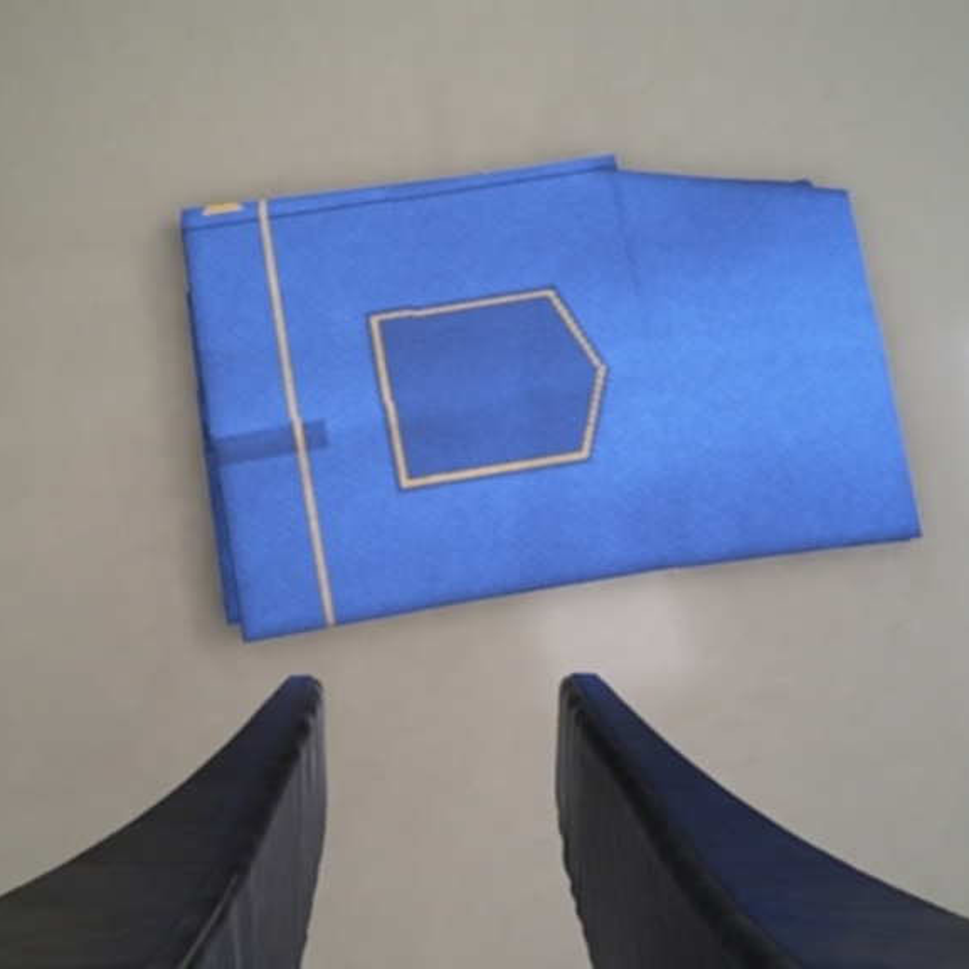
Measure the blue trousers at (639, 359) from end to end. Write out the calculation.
Actual size ≈ 24.5 cm
Edges: (200, 428), (877, 323)
Apparent size = sqrt((877 - 200)^2 + (428 - 323)^2) = 685 px
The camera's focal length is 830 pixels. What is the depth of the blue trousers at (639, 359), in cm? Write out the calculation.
Depth = focal length * actual size / apparent size = 830 * 24.5 / 685 = 29.7 cm
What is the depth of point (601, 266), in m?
0.30
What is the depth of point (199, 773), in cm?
8.6
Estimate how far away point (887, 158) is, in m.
0.33
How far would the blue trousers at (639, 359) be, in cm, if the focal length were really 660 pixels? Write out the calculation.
Depth = focal length * actual size / apparent size = 660 * 24.5 / 685 = 23.6 cm
